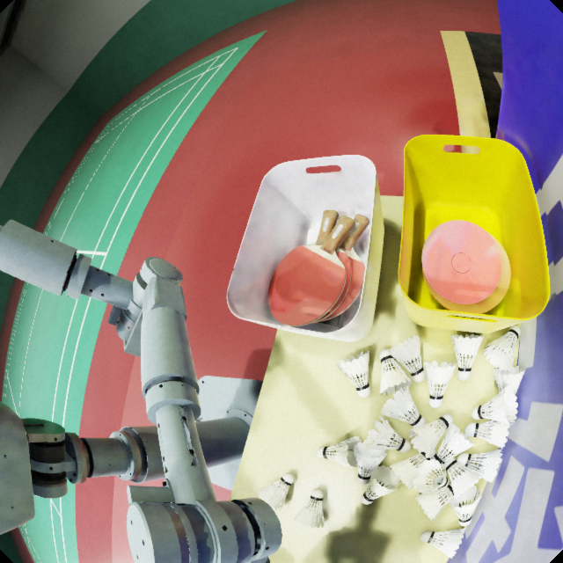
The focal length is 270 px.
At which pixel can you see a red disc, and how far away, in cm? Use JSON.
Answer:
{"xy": [462, 287], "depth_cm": 42.5}

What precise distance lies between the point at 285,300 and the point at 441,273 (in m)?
0.313

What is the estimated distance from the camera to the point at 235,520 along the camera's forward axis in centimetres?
11.6

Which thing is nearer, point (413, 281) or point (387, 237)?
point (413, 281)

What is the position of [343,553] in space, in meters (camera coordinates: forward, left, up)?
(0.345, -0.131, -0.577)

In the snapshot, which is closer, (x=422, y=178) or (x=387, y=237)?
(x=422, y=178)

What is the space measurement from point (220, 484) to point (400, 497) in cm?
84.5

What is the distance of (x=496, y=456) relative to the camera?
11.05 inches

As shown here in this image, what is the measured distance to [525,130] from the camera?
0.979ft

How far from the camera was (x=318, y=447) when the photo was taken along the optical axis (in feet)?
1.548

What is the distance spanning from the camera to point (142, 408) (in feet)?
5.466

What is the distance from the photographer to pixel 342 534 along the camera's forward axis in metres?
0.369

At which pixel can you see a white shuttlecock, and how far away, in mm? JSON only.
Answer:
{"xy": [274, 502], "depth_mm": 413}

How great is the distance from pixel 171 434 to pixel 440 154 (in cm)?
58.0

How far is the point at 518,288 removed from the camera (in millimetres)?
332

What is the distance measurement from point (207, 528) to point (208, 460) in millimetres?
733

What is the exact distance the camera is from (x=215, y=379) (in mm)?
1081

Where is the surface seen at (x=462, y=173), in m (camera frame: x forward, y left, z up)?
(0.427, -0.368, 0.219)

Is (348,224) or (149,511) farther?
(348,224)
